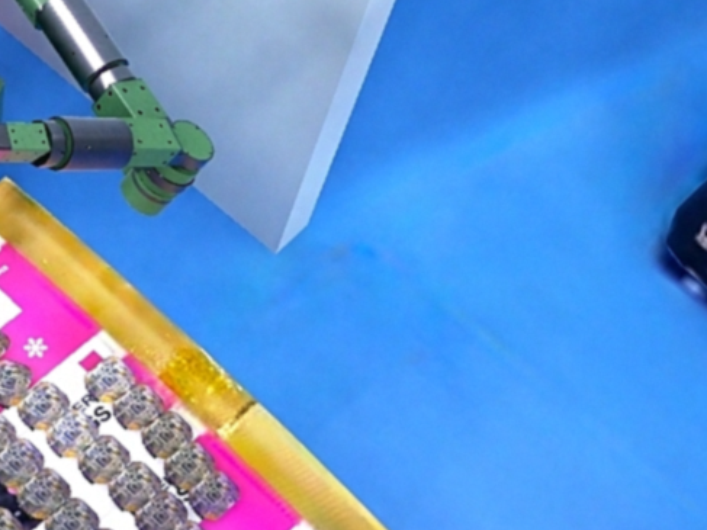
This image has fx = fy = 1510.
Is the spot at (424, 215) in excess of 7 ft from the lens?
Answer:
Yes
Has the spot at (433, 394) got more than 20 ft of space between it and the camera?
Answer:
No
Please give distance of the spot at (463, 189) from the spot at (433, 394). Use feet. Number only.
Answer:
1.6
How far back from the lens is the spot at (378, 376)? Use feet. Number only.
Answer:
9.5
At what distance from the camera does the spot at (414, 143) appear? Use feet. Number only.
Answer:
10.5
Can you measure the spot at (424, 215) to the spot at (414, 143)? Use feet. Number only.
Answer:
0.6
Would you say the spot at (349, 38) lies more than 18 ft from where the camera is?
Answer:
No
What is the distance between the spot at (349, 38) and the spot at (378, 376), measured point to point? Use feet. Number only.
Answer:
2.5
